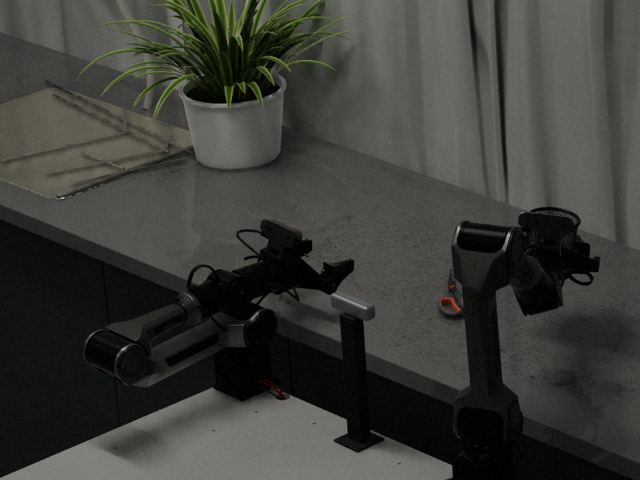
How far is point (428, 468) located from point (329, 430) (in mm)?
220

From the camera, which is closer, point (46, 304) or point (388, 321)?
point (388, 321)

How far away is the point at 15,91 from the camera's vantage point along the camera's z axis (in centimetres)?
566.4

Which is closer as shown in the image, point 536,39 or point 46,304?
point 536,39

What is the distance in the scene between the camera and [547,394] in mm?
4134

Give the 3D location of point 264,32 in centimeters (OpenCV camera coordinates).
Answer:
(-10.7, -40.2, 502.1)

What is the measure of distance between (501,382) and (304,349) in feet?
1.99

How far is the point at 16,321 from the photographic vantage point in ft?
17.02

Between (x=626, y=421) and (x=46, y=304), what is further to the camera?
(x=46, y=304)

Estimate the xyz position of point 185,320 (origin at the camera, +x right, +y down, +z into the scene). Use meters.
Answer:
(-0.222, 0.134, 4.294)

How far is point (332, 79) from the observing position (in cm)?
523.5

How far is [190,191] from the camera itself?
504.6cm

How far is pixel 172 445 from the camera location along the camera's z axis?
168.34 inches

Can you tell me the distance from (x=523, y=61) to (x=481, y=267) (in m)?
0.98

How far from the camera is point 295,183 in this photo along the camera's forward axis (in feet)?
16.57

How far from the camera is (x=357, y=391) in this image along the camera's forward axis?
4187 millimetres

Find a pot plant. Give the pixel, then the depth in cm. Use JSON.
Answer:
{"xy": [247, 100], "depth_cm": 511.9}

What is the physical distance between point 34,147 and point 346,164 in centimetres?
67.1
